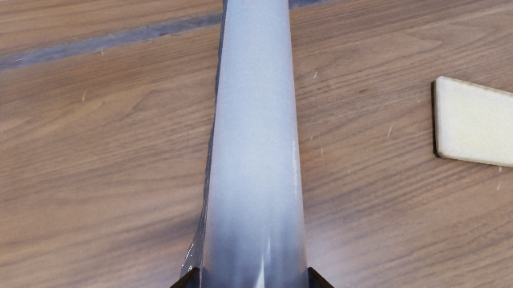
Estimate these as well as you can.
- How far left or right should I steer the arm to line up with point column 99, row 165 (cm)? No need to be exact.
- 13 cm left
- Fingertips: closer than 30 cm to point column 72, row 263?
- yes
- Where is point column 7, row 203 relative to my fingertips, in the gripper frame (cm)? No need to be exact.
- 19 cm left, 3 cm down, 8 cm forward
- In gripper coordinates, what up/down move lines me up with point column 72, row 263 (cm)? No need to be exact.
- 6 cm down
